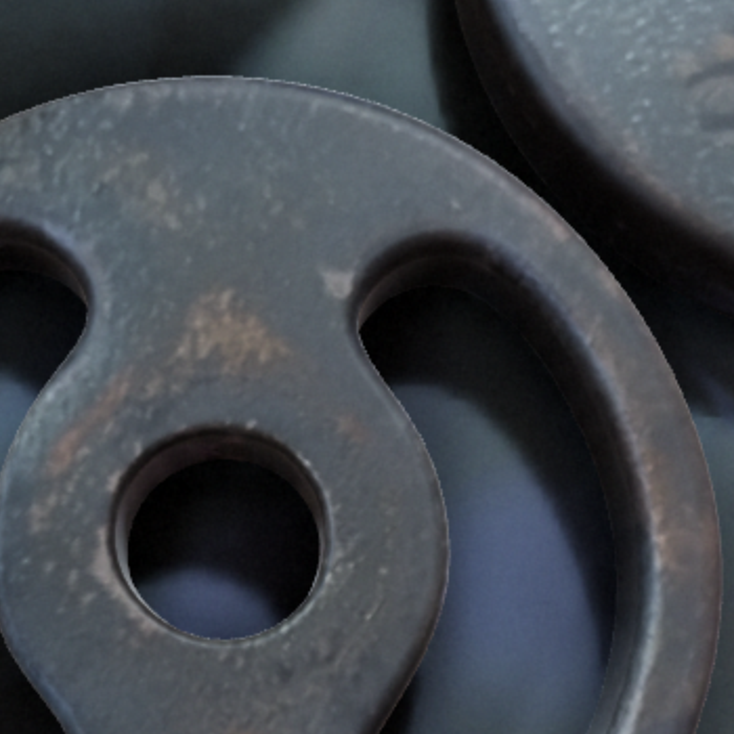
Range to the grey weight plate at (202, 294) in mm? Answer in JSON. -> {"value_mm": 217}
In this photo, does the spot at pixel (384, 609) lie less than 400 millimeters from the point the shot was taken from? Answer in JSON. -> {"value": true}
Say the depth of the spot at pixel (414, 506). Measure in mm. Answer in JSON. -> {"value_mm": 210}
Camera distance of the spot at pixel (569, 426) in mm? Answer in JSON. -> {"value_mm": 237}
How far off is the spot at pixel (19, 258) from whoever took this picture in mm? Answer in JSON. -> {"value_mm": 230}
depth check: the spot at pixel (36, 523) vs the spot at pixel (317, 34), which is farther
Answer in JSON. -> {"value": "spot at pixel (317, 34)"}
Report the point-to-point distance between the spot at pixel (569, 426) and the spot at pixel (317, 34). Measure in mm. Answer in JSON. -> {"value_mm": 79}
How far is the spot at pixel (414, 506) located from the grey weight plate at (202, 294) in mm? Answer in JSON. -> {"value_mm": 44}
